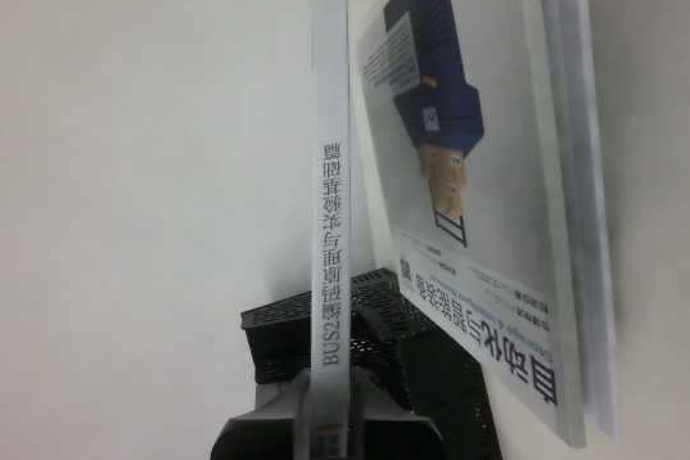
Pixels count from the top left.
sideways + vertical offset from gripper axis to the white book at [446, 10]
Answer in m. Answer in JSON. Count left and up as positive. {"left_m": -0.064, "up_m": 0.202}
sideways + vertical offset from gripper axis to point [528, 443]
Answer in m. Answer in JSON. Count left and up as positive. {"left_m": -0.189, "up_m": -0.140}
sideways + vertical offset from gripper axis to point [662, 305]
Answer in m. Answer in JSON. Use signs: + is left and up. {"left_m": -0.174, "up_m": 0.040}
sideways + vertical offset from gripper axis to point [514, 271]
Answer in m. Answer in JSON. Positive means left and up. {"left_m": -0.101, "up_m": 0.056}
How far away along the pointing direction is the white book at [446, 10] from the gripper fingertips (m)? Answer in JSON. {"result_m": 0.014}
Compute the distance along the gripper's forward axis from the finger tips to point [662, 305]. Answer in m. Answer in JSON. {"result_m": 0.008}
